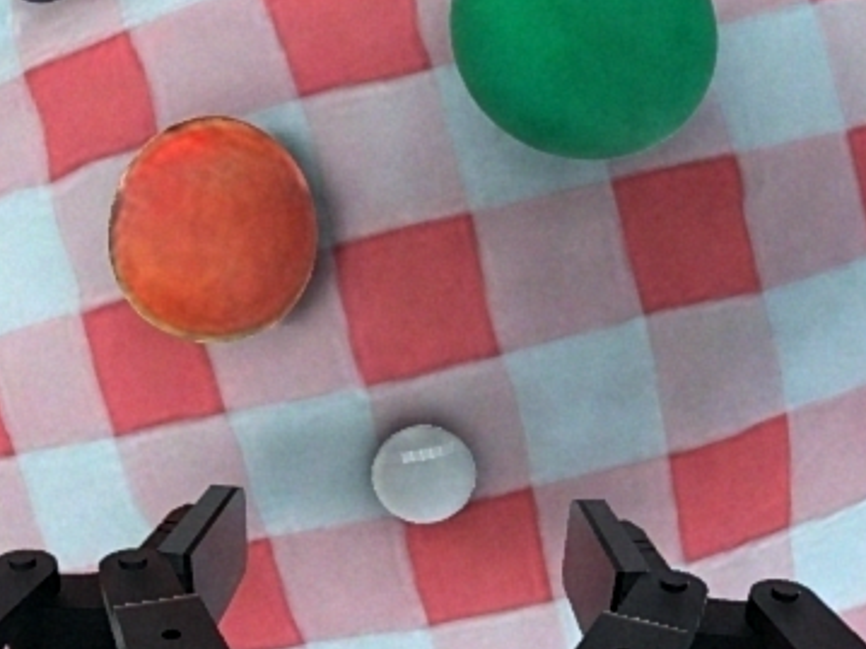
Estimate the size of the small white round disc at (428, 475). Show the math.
Physical span ≈ 2.9 cm
Edges: (378, 451), (469, 496)
Apparent span = √((469 - 378)² + (496 - 451)²) = 102 px
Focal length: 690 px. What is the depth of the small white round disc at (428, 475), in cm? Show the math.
Distance = focal length · physical span / apparent span = 690 · 2.9 / 102 = 19.6 cm
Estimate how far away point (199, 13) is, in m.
0.181
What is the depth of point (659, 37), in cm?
12.1
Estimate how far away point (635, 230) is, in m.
0.182
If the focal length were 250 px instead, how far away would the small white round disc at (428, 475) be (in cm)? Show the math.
Distance = focal length · physical span / apparent span = 250 · 2.9 / 102 = 7.1 cm
